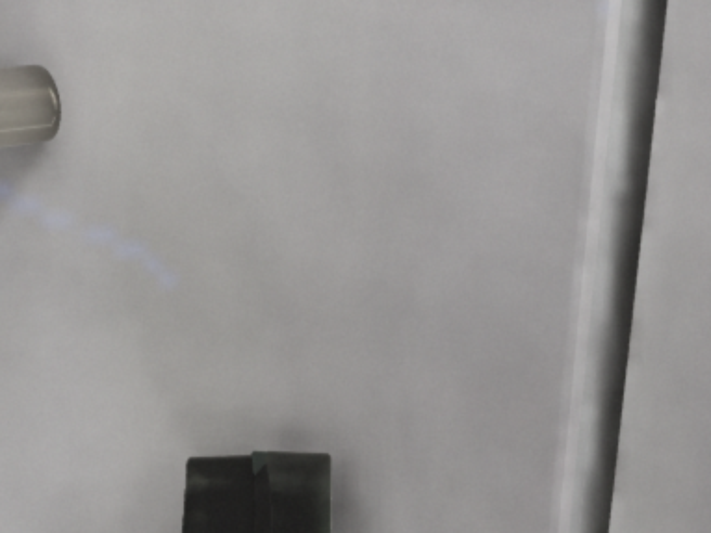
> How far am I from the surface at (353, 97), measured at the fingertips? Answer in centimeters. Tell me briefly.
About 3.7 cm straight-line.
